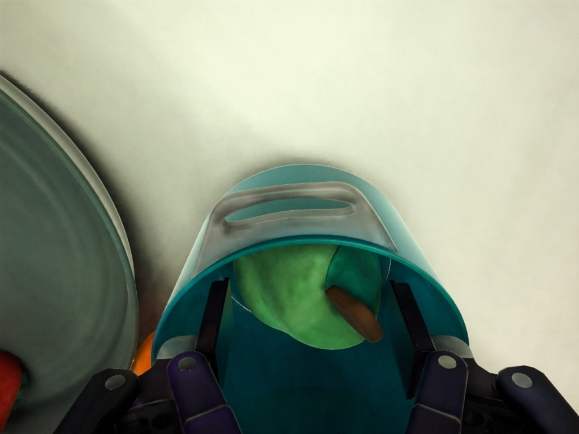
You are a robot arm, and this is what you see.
jaw tip to point (x=16, y=304) distance: 165 mm
gripper move toward point (x=382, y=95): Right: 33 mm / up: 65 mm / forward: 55 mm
fingertips to point (x=48, y=188) along approach axis: 45 mm
point (x=48, y=188) up/down from approach axis (gripper frame): Up: 25 mm
gripper lateral delta to point (x=48, y=188): Left: 119 mm
